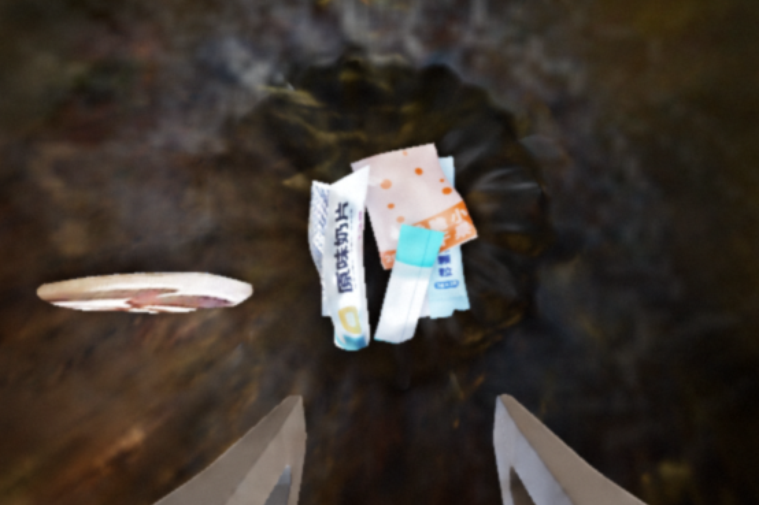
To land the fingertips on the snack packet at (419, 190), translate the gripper 1.2 cm right, 0.9 cm up and 16.3 cm forward.
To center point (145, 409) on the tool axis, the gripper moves 10.8 cm left and 6.2 cm down.
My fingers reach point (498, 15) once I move 3.9 cm right, 9.5 cm up and 11.6 cm forward.
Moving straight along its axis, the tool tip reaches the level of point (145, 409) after 6.6 cm.
